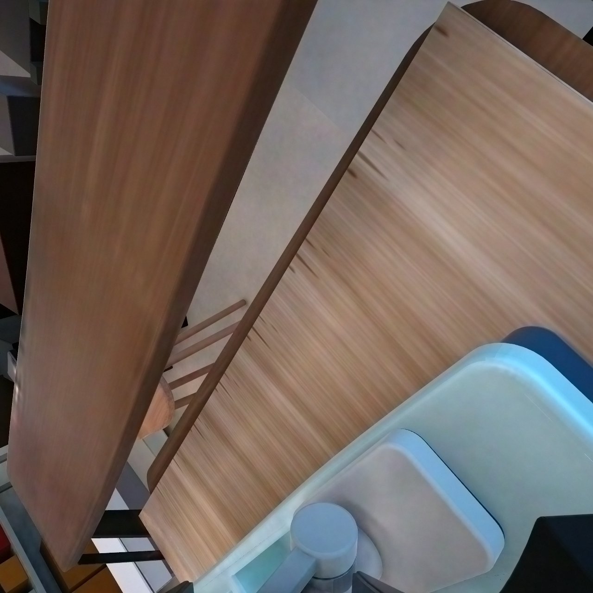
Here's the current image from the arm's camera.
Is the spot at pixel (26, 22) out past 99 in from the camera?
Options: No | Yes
No

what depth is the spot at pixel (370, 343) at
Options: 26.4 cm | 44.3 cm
26.4 cm

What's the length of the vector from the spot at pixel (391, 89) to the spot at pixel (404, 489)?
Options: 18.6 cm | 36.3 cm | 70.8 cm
18.6 cm

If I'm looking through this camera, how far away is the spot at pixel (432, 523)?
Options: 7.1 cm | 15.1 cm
15.1 cm

